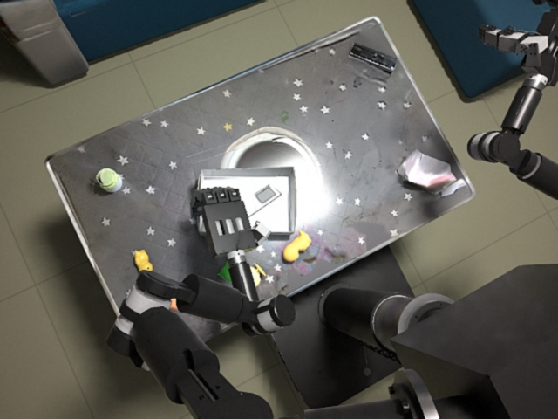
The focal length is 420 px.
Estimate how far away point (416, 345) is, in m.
0.636
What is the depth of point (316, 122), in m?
1.342
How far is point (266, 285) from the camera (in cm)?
123.9
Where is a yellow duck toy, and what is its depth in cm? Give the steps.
Pixel: (303, 239)
Edge pixels: (285, 259), (307, 234)
Apparent size = sqrt((307 - 285)^2 + (259 - 234)^2) = 33 px
Actual size ≈ 10.0 cm
Depth = focal length * actual size / apparent size = 420 * 10.0 / 33 = 127.3 cm
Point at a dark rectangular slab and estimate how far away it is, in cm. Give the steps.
Pixel: (357, 48)
Edge pixels: (351, 48), (395, 65)
Apparent size = sqrt((395 - 351)^2 + (65 - 48)^2) = 47 px
Actual size ≈ 15.7 cm
Depth = focal length * actual size / apparent size = 420 * 15.7 / 47 = 140.3 cm
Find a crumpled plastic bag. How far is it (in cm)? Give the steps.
Pixel: (430, 168)
Edge pixels: (403, 161), (450, 184)
Apparent size = sqrt((450 - 403)^2 + (184 - 161)^2) = 52 px
Actual size ≈ 16.8 cm
Depth = focal length * actual size / apparent size = 420 * 16.8 / 52 = 135.7 cm
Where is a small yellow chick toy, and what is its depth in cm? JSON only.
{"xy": [146, 265], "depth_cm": 117.1}
